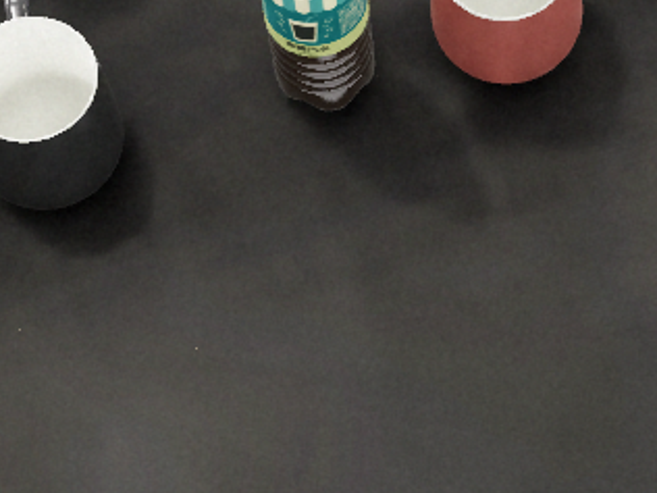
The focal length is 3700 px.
depth of the black cup @ <38, 136>
Measure in feet.
7.4 feet
depth of the cola bottle @ <333, 34>
Measure in feet.
7.1 feet
depth of the point at <649, 431>
Measure in feet.
7.1 feet
